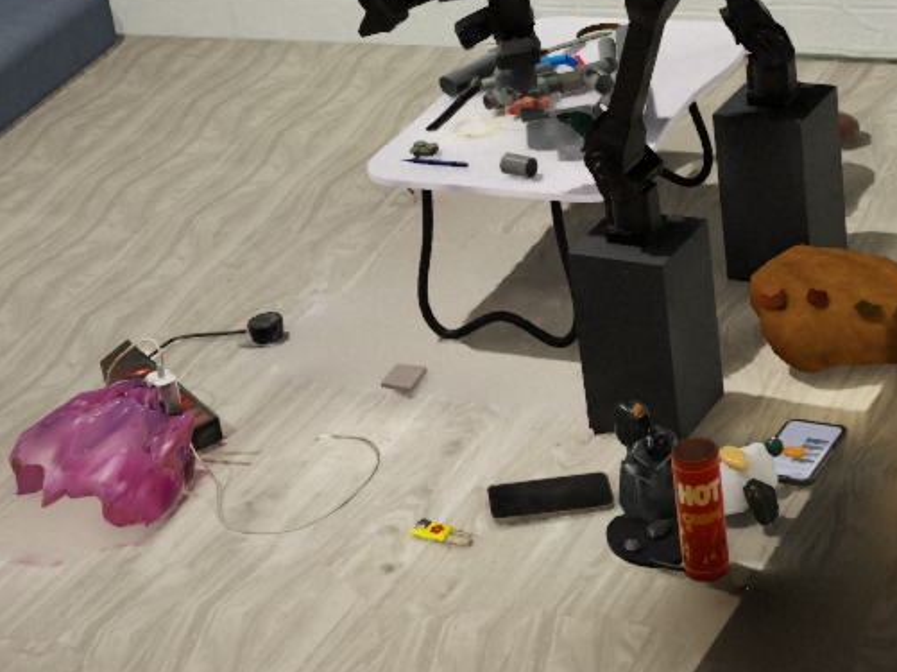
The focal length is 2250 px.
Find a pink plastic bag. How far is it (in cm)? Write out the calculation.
Location: (72, 443)
Opposite edges: (29, 428), (194, 468)
Apparent span = sqrt((194 - 29)^2 + (468 - 428)^2) = 170 px
True span: about 24.5 cm
Distance = focal length * true span / apparent span = 2250 * 24.5 / 170 = 324.3 cm
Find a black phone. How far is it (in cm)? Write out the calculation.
Location: (507, 508)
Opposite edges: (488, 505), (611, 489)
Apparent span = sqrt((611 - 488)^2 + (505 - 489)^2) = 124 px
True span: about 16.2 cm
Distance = focal length * true span / apparent span = 2250 * 16.2 / 124 = 294.0 cm
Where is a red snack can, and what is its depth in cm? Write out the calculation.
Location: (699, 508)
Opposite edges: (693, 437), (707, 582)
Apparent span = sqrt((707 - 693)^2 + (582 - 437)^2) = 146 px
True span: about 18.0 cm
Distance = focal length * true span / apparent span = 2250 * 18.0 / 146 = 277.4 cm
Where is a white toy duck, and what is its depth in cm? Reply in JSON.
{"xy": [747, 479], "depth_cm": 285.4}
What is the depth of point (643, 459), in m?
2.905
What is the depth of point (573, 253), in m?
2.969
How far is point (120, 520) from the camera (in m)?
3.016
